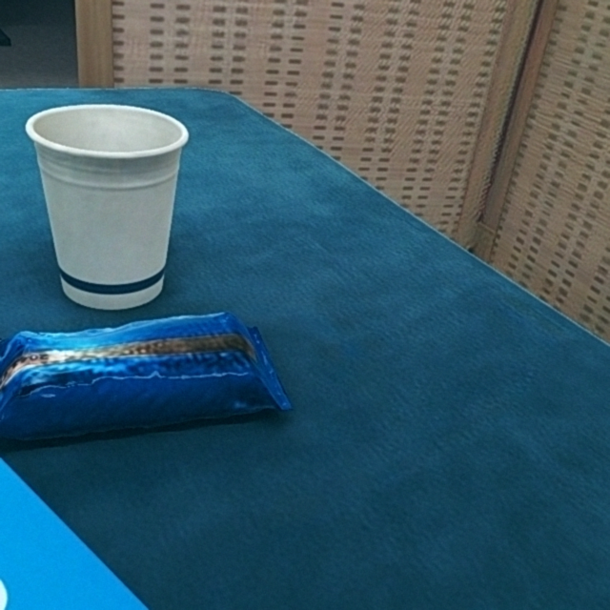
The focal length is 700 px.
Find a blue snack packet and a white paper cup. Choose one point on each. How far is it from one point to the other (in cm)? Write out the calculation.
Blue snack packet: at (191, 366), depth ~ 27.6 cm
White paper cup: at (91, 210), depth ~ 31.6 cm
Difference in the image plane ~ 8.4 cm
Depth difference = 31.6 - 27.6 = 4.0 cm
Distance = sqrt(difference in the image plane**2 + depth difference**2) = sqrt(8.4**2 + 4.0**2) = 9.3 cm
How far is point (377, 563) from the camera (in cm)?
23.9
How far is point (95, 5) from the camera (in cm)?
66.0
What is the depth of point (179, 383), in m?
0.27
